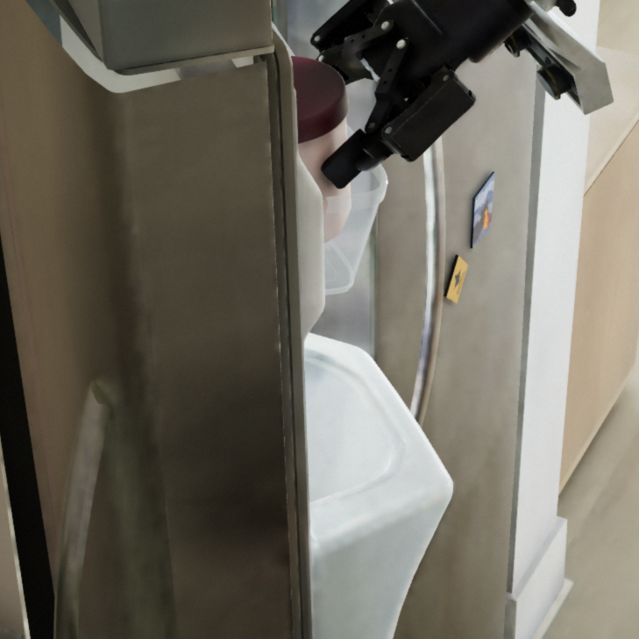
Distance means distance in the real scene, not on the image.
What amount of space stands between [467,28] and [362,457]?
41.6cm

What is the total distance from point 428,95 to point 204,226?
0.582 ft

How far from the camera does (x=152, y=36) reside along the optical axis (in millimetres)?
1059

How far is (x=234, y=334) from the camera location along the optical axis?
1198 millimetres

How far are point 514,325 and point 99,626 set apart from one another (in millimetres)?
1147

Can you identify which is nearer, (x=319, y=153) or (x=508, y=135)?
(x=319, y=153)

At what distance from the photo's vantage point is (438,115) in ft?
4.025

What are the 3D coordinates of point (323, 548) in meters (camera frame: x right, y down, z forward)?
(0.002, 0.160, 1.386)

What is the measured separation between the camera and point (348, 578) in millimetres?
1423

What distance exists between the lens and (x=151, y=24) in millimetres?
1054

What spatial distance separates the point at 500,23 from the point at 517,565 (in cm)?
182.4

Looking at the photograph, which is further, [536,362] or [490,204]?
[536,362]

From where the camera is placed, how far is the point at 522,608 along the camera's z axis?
301.5 cm

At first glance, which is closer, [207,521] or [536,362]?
[207,521]

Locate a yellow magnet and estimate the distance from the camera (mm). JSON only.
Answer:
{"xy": [457, 273], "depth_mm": 2186}

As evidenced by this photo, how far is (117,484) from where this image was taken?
1295 mm

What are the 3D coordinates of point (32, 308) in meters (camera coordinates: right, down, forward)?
(-0.203, -0.007, 1.401)

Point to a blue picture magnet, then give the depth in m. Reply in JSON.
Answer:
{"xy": [479, 215], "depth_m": 2.218}

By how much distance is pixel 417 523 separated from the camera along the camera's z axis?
4.766 feet
